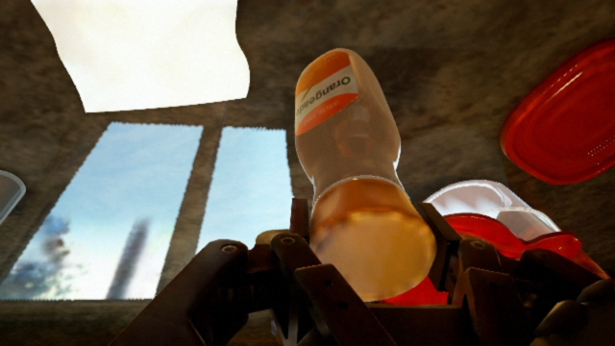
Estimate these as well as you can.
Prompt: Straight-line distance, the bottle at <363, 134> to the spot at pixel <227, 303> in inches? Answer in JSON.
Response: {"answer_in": 4.0}

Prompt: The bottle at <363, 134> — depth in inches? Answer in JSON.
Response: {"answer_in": 7.1}

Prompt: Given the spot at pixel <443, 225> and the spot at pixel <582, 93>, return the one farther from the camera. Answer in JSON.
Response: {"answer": "spot at pixel <582, 93>"}

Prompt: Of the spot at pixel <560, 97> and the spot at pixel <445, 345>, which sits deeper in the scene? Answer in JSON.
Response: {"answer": "spot at pixel <560, 97>"}

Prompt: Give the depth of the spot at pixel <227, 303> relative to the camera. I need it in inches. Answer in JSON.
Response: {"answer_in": 4.5}

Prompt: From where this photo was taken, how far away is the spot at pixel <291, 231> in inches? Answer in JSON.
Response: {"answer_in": 5.2}

